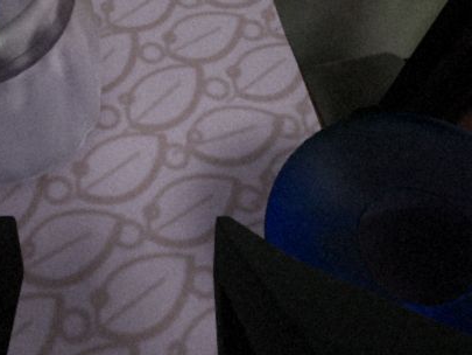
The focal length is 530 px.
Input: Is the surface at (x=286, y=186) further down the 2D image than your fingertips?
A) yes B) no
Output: B) no
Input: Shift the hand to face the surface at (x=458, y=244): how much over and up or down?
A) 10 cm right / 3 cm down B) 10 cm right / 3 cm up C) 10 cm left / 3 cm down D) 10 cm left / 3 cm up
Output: A) 10 cm right / 3 cm down
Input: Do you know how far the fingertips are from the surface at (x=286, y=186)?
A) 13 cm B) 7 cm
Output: B) 7 cm
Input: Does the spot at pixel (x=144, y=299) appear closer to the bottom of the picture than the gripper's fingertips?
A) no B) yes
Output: B) yes
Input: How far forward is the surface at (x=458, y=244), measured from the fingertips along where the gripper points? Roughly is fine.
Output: 5 cm.
